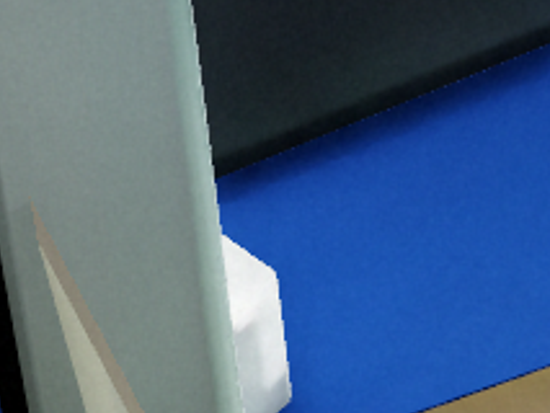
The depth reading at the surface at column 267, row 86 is 4.5 ft.
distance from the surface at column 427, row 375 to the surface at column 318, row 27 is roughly 0.4 ft
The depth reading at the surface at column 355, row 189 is 4.5 ft.
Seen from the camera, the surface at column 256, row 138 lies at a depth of 4.5 ft.
